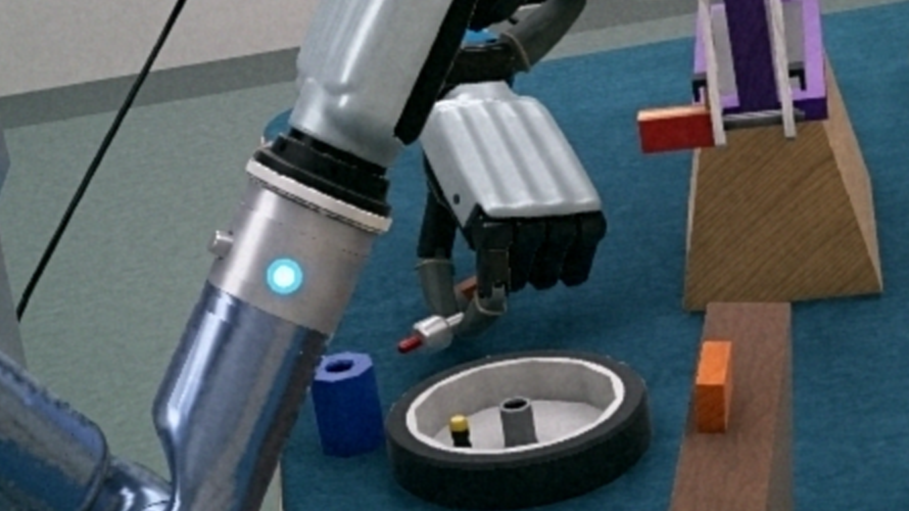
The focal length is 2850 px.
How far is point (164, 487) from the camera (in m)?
1.173
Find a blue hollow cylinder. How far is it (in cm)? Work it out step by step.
Location: (340, 413)
Opposite edges: (337, 353), (354, 455)
Apparent size = sqrt((354 - 337)^2 + (455 - 353)^2) = 103 px
Physical size: about 5.7 cm
Distance = focal length * physical size / apparent size = 2850 * 5.7 / 103 = 157.7 cm
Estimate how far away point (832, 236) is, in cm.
163.2
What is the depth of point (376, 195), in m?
1.153
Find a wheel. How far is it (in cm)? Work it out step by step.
Location: (462, 462)
Opposite edges: (388, 452), (649, 408)
Apparent size = sqrt((649 - 388)^2 + (452 - 408)^2) = 265 px
Physical size: about 13.7 cm
Distance = focal length * physical size / apparent size = 2850 * 13.7 / 265 = 147.3 cm
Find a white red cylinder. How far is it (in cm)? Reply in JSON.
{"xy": [434, 332], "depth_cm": 161.4}
